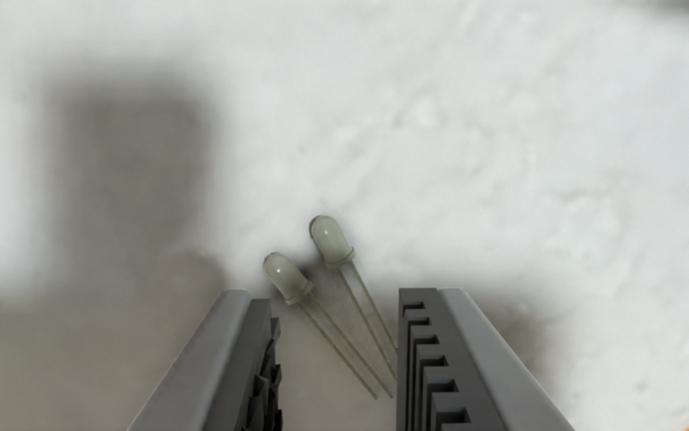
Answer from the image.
In camera coordinates, pixel (143, 7) has a depth of 0.098 m.
Of the two, pixel (348, 370) and pixel (452, 301), the farther is pixel (348, 370).
In this image, the depth of pixel (632, 65) is roughly 0.102 m.
Measured in 3D, the distance from pixel (143, 7) to pixel (387, 91) is 0.042 m.
